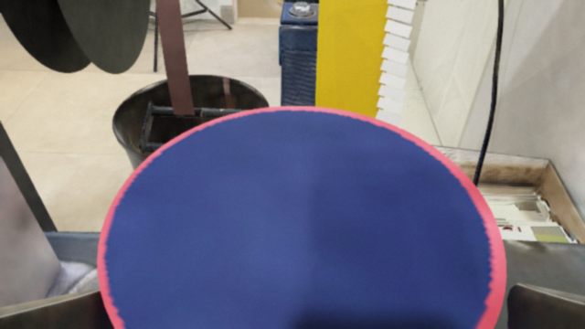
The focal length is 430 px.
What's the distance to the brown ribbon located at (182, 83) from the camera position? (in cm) 71.5cm
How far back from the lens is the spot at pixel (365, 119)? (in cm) 14.0cm
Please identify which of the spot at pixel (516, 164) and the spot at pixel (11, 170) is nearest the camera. The spot at pixel (11, 170)
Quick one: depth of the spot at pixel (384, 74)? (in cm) 37.9cm
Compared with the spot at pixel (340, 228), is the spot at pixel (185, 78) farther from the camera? Yes
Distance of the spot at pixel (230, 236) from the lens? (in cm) 10.3cm
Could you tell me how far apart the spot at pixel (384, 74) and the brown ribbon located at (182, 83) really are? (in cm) 43.0cm
